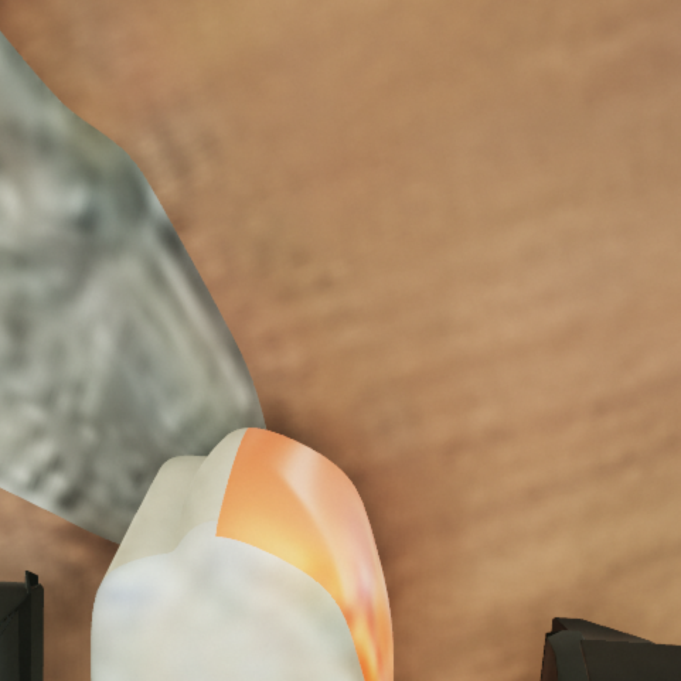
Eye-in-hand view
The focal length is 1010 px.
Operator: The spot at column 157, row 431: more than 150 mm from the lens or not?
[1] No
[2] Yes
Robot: [1]
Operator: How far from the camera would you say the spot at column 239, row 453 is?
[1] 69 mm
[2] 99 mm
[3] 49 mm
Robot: [2]
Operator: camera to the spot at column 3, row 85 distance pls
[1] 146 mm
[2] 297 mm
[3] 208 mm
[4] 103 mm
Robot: [4]
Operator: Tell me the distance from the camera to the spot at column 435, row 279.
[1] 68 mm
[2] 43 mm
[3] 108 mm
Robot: [3]
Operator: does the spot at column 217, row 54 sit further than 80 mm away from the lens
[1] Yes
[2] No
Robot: [1]
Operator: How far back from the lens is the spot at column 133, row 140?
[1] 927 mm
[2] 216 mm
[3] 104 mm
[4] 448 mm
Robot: [3]
